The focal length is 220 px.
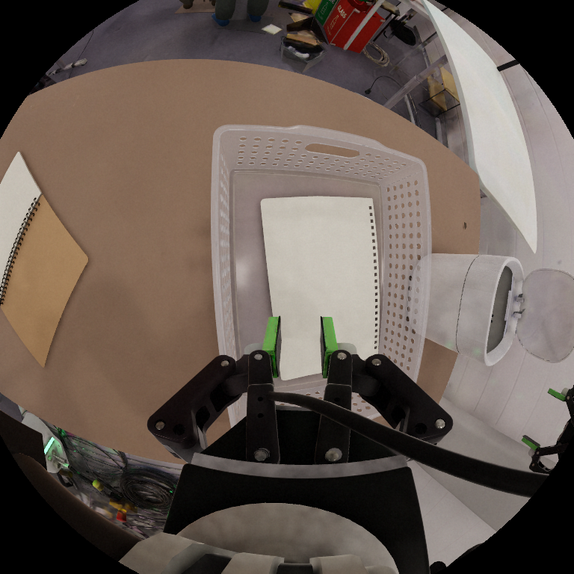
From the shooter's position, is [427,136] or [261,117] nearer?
[261,117]

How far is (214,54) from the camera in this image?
841 mm

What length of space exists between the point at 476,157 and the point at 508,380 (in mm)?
1305

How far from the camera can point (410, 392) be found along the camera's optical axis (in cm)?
8.3

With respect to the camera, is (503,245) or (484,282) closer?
(484,282)

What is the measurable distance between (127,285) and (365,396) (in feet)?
0.813

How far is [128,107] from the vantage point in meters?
0.163

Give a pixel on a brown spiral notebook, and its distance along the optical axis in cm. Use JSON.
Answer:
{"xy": [38, 303], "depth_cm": 16.4}

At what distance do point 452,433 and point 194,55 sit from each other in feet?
9.869

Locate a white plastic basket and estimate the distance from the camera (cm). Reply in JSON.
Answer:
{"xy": [247, 242], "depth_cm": 22.6}

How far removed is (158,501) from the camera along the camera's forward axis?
393 millimetres

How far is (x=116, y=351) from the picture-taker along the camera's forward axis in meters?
0.207

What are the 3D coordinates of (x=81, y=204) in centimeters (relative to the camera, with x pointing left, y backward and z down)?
(24.6, -17.1, -9.9)

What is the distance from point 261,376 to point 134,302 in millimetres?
191

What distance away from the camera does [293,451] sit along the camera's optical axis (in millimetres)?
68

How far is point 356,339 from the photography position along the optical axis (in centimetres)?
27.0

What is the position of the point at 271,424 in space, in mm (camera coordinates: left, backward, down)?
(6, -74, 52)

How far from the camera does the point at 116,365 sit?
0.208 metres

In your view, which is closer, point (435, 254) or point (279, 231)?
point (279, 231)
